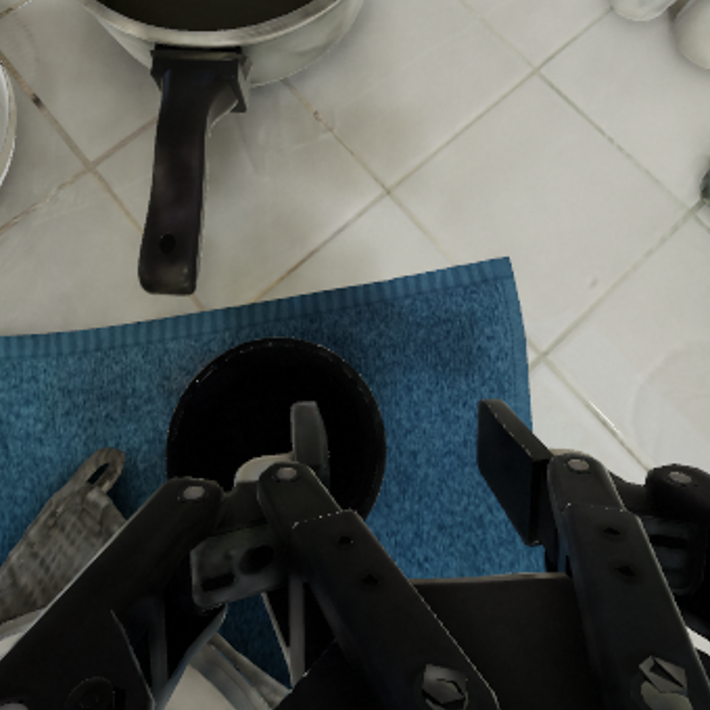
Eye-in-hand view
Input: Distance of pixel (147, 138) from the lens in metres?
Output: 0.268 metres
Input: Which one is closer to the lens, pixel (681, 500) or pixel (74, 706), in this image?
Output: pixel (74, 706)
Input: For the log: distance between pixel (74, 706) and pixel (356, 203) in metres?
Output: 0.238 metres
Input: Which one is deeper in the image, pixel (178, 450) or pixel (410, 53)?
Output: pixel (410, 53)
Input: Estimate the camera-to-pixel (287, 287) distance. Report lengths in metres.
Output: 0.268 metres
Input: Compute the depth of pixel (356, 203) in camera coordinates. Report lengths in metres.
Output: 0.272 metres
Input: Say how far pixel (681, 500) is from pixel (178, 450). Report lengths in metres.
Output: 0.156 metres
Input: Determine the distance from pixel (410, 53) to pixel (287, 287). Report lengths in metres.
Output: 0.150 metres
